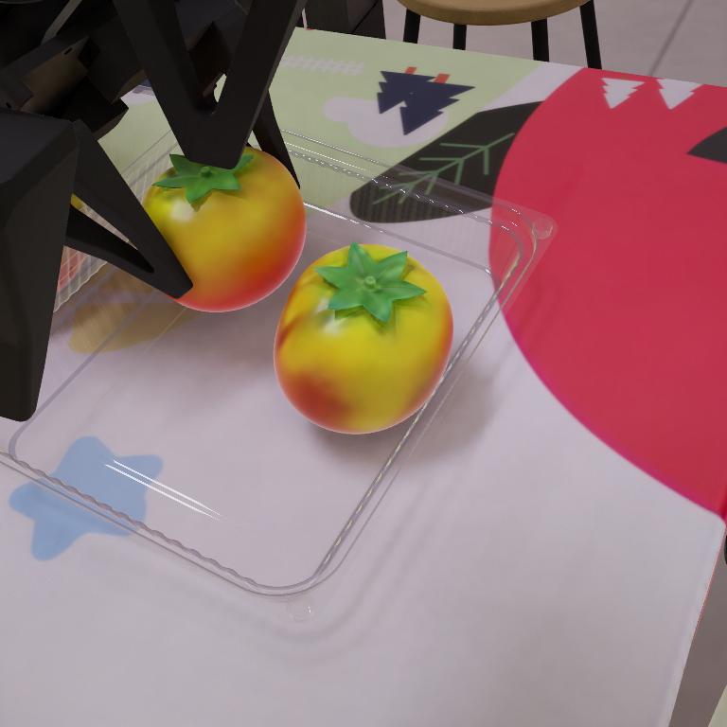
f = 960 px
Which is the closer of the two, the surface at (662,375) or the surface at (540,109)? the surface at (662,375)
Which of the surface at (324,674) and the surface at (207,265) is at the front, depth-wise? the surface at (324,674)
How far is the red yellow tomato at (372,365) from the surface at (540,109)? around 264 millimeters
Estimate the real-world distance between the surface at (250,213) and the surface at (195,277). around 34 millimeters
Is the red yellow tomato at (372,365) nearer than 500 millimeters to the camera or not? yes
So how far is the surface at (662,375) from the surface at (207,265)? around 190 millimeters
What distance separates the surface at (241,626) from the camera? around 333 millimeters
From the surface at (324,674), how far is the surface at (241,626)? around 35 millimeters
